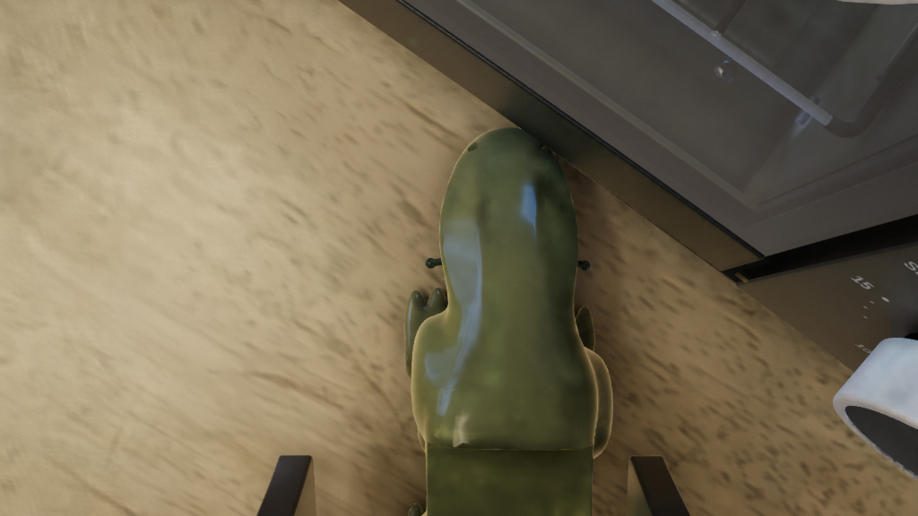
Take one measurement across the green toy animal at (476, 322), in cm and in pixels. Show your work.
Physical size ≈ 4.6 cm
Edge pixels: (404, 324), (592, 320)
Apparent size = √((592 − 404)² + (324 − 320)²) = 188 px
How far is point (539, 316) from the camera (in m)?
0.179
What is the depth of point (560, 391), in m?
0.175
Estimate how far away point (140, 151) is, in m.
0.230
